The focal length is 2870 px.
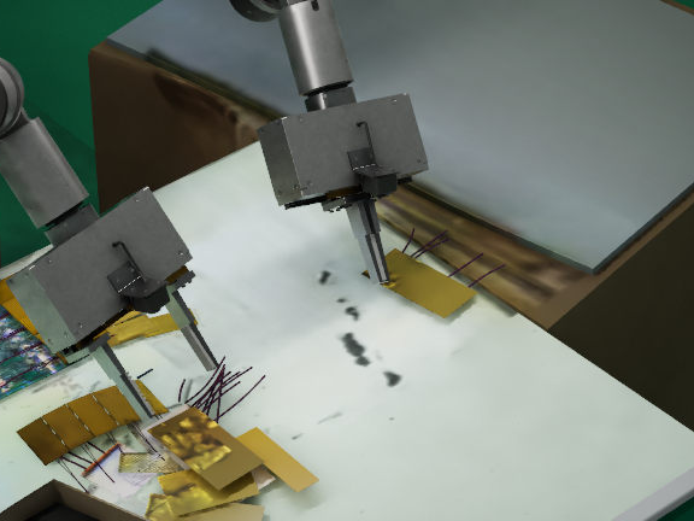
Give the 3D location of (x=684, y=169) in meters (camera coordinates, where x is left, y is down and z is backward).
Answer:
(-0.329, -0.089, -2.791)

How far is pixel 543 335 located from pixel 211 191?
1.224 ft

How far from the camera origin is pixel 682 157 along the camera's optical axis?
2.806 meters

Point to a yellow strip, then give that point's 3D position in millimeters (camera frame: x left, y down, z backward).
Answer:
(209, 438), at (118, 153, -2464)

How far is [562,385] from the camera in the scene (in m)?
2.550

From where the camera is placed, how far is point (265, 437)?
2.468m

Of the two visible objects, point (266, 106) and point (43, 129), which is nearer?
point (43, 129)

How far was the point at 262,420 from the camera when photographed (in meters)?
2.509

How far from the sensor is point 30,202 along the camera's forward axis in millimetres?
2397

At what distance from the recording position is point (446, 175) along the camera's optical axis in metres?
2.778

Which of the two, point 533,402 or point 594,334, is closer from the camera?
point 533,402

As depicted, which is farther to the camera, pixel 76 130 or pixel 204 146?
pixel 76 130

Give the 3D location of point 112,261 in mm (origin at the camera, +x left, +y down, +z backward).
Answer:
(197, 1, -2408)

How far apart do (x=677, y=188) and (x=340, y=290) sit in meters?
0.359

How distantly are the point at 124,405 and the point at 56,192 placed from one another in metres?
0.223

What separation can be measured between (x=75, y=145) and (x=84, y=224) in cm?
174.2

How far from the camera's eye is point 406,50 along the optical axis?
2.941 meters

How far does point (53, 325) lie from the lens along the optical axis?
237.8 cm
